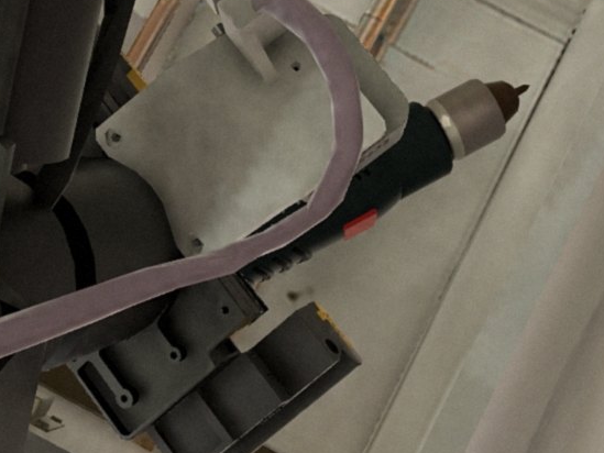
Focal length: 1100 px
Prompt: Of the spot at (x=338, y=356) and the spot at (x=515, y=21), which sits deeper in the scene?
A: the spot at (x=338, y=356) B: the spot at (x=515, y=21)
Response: B

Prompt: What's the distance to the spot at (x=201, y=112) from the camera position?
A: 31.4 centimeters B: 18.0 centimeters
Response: A

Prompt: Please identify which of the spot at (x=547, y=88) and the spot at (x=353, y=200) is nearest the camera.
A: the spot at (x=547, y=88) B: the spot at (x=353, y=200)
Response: B

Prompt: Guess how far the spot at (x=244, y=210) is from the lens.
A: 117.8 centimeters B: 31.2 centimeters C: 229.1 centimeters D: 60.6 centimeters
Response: B

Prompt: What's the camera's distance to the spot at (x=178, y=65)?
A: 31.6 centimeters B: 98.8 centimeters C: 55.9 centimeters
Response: A

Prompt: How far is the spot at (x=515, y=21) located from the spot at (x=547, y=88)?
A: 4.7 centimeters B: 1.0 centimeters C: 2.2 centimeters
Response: A

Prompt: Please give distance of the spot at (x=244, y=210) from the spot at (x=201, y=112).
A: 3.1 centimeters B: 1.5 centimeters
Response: A

